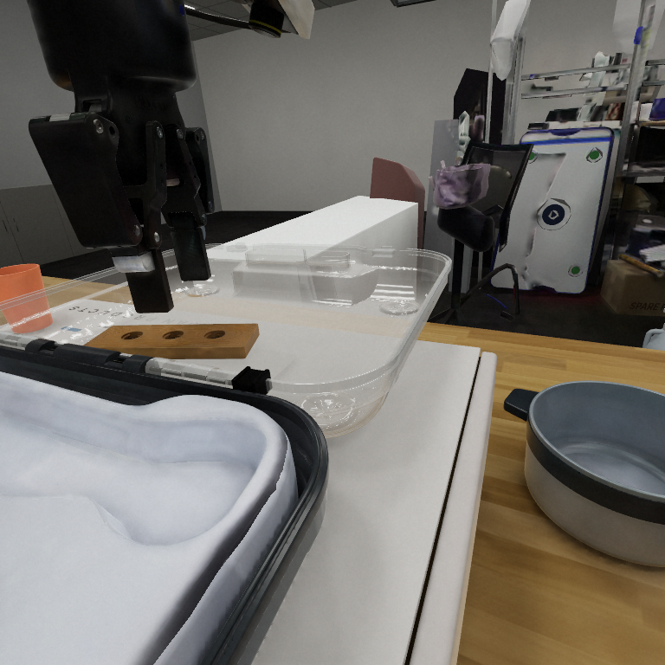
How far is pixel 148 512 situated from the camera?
0.393 ft

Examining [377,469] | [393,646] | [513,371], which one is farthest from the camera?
[513,371]

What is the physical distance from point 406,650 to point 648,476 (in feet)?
0.961

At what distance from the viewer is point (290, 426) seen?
5.68 inches

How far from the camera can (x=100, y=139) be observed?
0.579 feet

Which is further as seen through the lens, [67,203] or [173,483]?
[67,203]

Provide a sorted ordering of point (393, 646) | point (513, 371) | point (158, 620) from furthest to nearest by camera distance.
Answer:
point (513, 371) > point (393, 646) > point (158, 620)

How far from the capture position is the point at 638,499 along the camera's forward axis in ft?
0.720

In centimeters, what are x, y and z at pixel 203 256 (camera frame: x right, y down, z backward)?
(-9.4, -5.5, -29.2)

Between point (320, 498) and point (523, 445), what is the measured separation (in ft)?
0.979

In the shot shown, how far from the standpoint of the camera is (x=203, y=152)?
0.952 ft

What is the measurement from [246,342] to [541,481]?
8.69 inches

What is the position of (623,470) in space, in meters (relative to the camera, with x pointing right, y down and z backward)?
(0.225, 0.107, -0.311)

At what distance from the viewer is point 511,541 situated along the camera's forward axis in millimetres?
265

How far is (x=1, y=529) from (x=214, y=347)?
6.63 inches

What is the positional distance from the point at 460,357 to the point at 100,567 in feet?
0.720

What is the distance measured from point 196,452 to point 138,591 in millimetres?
55

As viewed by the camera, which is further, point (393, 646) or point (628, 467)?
point (628, 467)

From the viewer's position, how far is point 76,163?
17.7 centimetres

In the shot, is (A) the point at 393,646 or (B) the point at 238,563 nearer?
(B) the point at 238,563

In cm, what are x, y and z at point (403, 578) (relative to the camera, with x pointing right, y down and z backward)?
(2.3, 7.9, -12.8)

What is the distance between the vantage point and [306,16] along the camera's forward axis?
24.4cm

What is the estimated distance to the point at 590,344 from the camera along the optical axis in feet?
1.660
